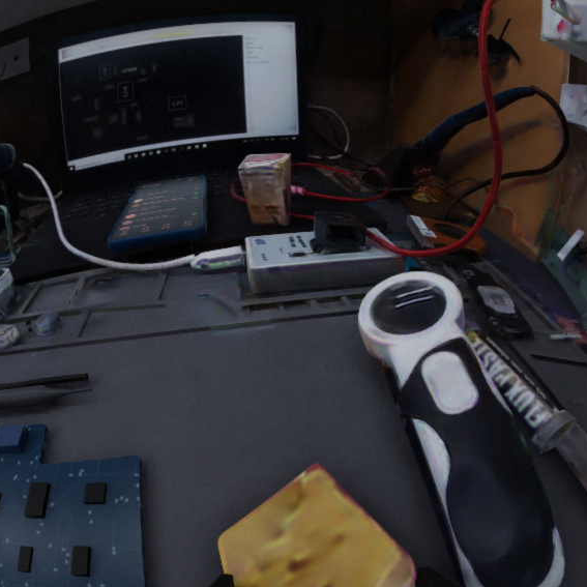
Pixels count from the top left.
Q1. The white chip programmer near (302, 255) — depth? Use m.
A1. ~0.223 m

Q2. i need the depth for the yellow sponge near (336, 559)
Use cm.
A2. ~8.0 cm

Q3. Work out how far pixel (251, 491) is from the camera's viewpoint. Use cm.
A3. ~11.6 cm

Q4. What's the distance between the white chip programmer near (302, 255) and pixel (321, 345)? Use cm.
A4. ~6.3 cm

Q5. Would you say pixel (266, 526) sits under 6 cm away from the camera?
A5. no

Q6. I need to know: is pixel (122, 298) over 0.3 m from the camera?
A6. no

